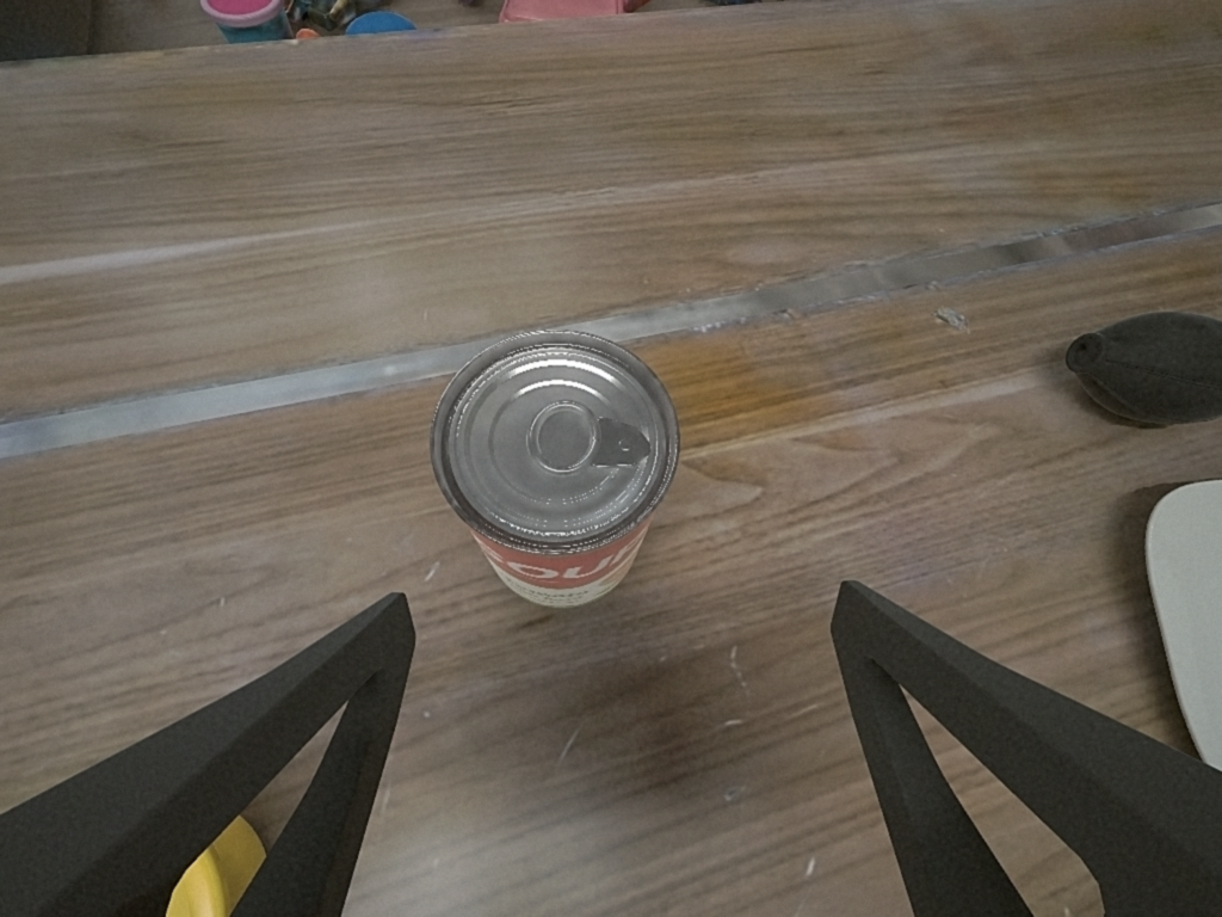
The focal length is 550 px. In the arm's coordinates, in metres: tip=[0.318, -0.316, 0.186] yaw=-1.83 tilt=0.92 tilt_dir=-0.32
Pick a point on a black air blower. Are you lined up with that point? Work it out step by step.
Black air blower: at (1186, 351)
Going straight down, the gripper lands at: (598, 650)
Offset right in the picture ≈ 0.255 m
Offset up in the picture ≈ 0.122 m
Picture right, in the arm's axes = (cos(yaw), sin(yaw)) = (cos(-1.83), sin(-1.83)) = (-0.256, -0.967)
Picture up, in the arm's axes = (-sin(yaw), cos(yaw)) = (0.967, -0.256)
Move = offset right · picture right + offset up · picture up = 0.255 · (-0.256, -0.967) + 0.122 · (0.967, -0.256) = (0.053, -0.278) m
Target = tip + move = (0.318, -0.316) + (0.053, -0.278) = (0.371, -0.594) m
Distance to move = √(0.053² + (-0.278)²) = 0.283 m
Lined up (within 0.02 m)? 0.283 ≥ 0.02, so no
